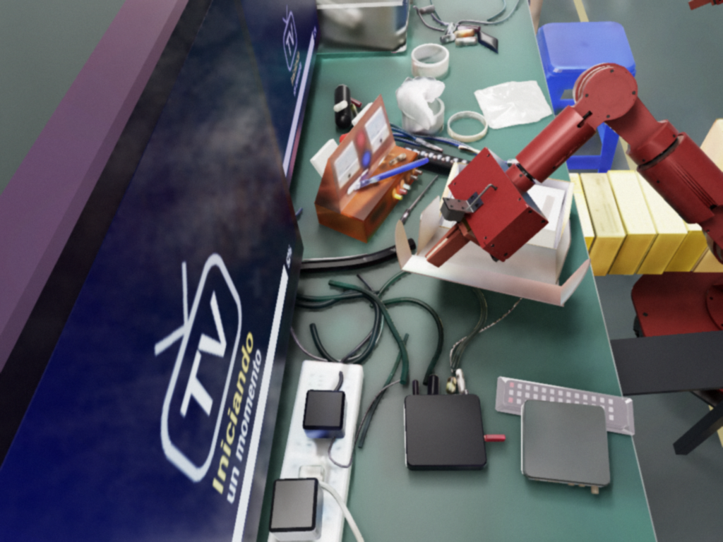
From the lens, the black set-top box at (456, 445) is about 73.5 cm away.
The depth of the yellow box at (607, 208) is 135.0 cm.
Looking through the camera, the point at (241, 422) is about 57.7 cm away.
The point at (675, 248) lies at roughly 133.2 cm from the camera.
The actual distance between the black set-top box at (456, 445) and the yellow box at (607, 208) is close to 87.8 cm.
